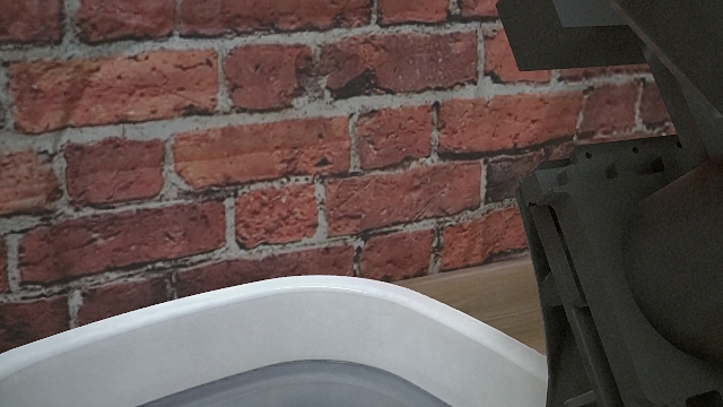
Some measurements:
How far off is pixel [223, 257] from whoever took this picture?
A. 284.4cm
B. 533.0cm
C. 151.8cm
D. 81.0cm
D. 81.0cm

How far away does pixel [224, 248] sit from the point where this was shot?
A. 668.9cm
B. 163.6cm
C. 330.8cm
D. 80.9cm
D. 80.9cm

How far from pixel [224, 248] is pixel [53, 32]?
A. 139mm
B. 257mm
B. 257mm

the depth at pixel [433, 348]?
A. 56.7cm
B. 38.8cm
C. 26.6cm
B. 38.8cm

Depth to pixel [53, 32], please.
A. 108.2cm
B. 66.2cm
B. 66.2cm

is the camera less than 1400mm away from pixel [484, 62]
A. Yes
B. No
A. Yes

